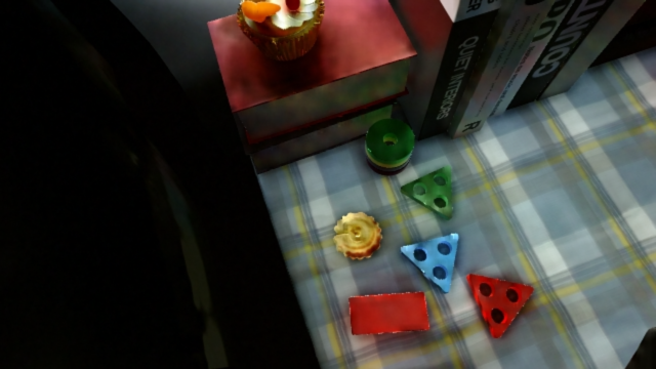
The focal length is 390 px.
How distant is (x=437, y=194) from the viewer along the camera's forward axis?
355 millimetres

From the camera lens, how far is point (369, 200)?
0.365 meters

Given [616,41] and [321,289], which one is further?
[616,41]

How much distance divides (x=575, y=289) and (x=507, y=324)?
0.226ft

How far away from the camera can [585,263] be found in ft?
1.084

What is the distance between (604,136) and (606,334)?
0.605 ft

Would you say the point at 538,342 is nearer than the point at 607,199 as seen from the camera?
Yes

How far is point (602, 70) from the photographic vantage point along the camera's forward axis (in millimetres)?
402

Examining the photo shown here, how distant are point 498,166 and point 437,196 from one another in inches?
2.71

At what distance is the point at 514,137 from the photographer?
14.87 inches

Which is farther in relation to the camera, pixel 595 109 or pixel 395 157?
pixel 595 109

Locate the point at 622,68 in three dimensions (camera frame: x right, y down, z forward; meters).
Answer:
(0.307, -0.121, 0.401)

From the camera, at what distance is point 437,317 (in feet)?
1.059

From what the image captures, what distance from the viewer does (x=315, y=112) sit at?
0.337m

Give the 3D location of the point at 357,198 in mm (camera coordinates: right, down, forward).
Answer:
(28, 13, 367)

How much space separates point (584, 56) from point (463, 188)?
154 mm

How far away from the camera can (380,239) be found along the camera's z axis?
13.68 inches

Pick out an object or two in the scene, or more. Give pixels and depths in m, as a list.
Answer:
- red rectangular block (411, 316): 0.298 m
- grey book (596, 45): 0.328 m
- blue triangle block (427, 248): 0.337 m
- green triangle block (432, 192): 0.356 m
